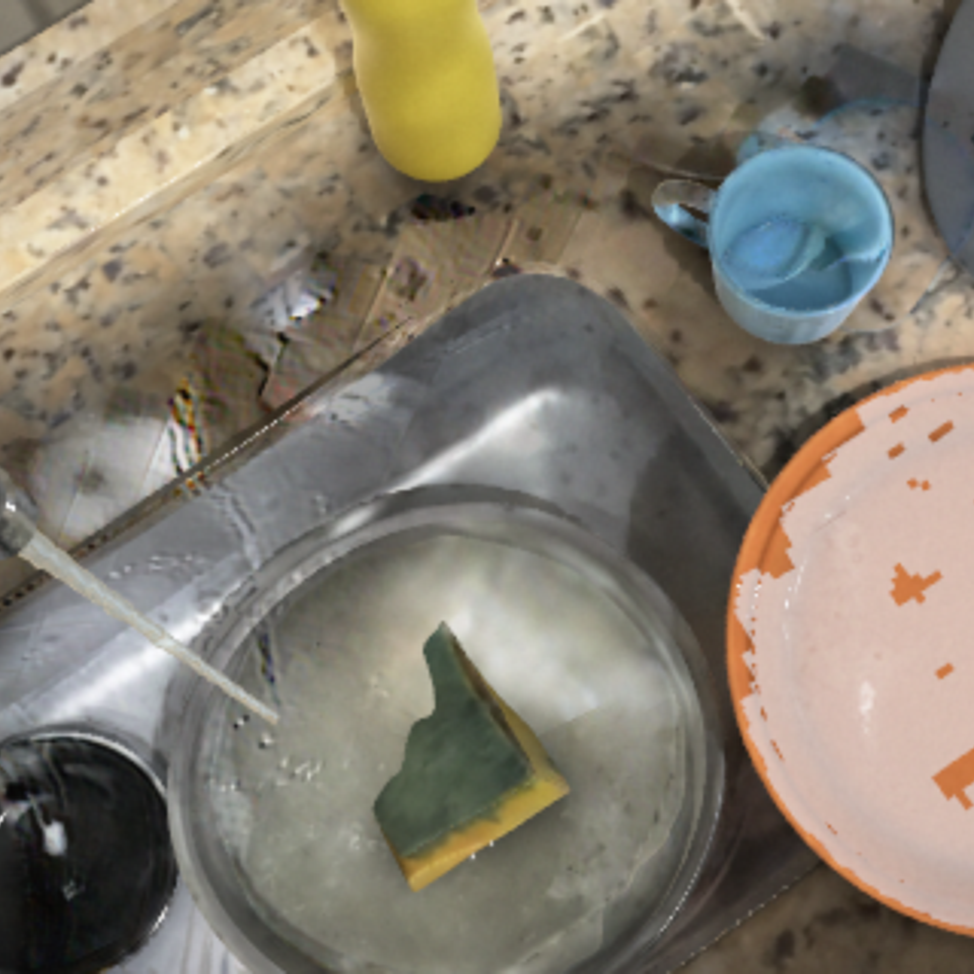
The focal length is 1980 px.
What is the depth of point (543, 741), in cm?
95.8
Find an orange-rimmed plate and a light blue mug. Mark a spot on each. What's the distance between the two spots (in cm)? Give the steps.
Orange-rimmed plate: pixel (905, 674), depth ≈ 85.1 cm
Light blue mug: pixel (817, 217), depth ≈ 89.3 cm
Gap across the image ≈ 20.5 cm
Depth gap = 89.3 - 85.1 = 4.2 cm
Total distance = sqrt(gap across the image^2 + depth gap^2) = sqrt(20.5^2 + 4.2^2) = 20.9 cm
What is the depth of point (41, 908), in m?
0.980
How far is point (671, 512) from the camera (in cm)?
103.1
